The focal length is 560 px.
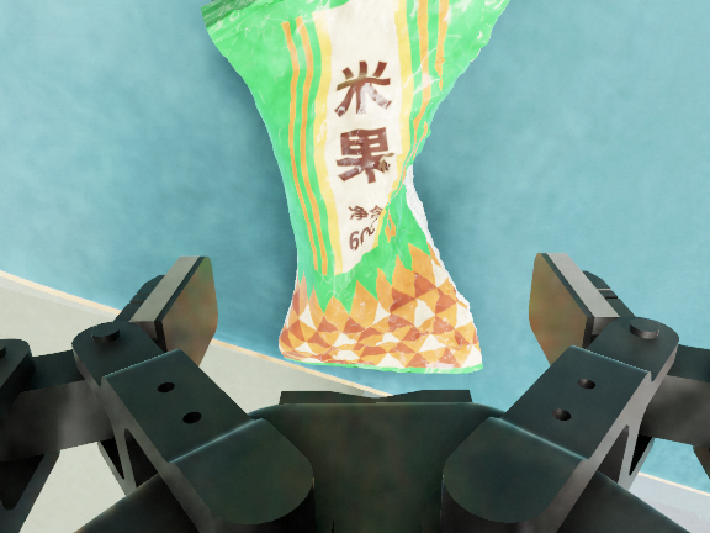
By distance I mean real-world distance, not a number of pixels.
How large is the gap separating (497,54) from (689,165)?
10.4 centimetres

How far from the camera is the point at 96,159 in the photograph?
10.31 inches

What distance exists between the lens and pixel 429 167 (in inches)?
10.19

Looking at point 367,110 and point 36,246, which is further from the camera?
point 36,246

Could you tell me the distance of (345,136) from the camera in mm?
180

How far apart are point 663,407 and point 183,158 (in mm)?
222

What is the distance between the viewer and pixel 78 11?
0.778 feet

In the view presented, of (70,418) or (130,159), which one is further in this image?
(130,159)

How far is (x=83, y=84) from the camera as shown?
249mm

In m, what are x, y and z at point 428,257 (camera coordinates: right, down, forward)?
(0.032, -0.004, 0.242)

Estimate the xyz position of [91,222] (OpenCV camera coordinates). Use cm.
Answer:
(-12.7, -2.1, 27.4)

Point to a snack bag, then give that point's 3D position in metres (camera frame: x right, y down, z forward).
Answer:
(354,104), at (0.000, -0.052, 0.179)

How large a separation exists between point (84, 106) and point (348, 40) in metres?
0.135

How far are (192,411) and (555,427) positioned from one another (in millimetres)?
49

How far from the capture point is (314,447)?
0.079m

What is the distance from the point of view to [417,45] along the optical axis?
0.180 metres

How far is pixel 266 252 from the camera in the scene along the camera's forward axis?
278 mm

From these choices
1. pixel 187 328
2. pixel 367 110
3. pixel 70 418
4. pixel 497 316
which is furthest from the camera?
pixel 497 316
